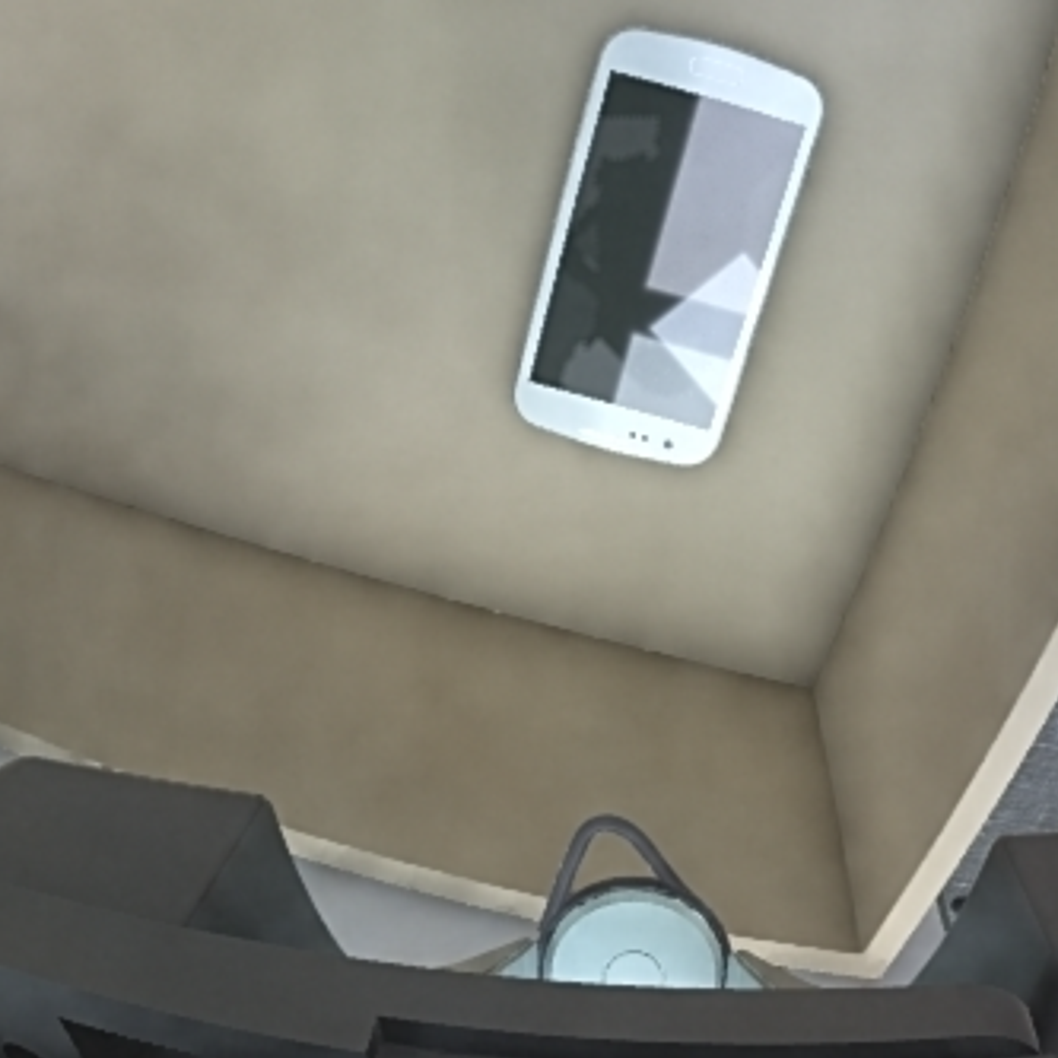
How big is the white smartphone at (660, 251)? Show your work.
Real size ≈ 12.8 cm
Edges: (600, 447), (724, 44)
Size in pixels = √((724 − 600)² + (447 − 44)²) = 422 px
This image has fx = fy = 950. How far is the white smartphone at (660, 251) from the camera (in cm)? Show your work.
Depth = focal length × real size / size in pixels = 950 × 12.8 / 422 = 28.8 cm
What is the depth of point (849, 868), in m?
0.26
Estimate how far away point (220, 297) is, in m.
0.29
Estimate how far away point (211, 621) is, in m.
0.28
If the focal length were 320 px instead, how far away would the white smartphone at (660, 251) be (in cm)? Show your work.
Depth = focal length × real size / size in pixels = 320 × 12.8 / 422 = 9.7 cm
